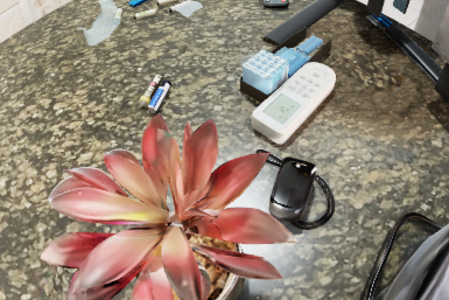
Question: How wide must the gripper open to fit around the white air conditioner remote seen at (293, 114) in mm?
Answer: A gripper closing on the white air conditioner remote seen at (293, 114) needs an opening of about 48mm.

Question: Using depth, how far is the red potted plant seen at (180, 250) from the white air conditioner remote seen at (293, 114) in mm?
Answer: The straight-line distance between the red potted plant seen at (180, 250) and the white air conditioner remote seen at (293, 114) is 232mm.

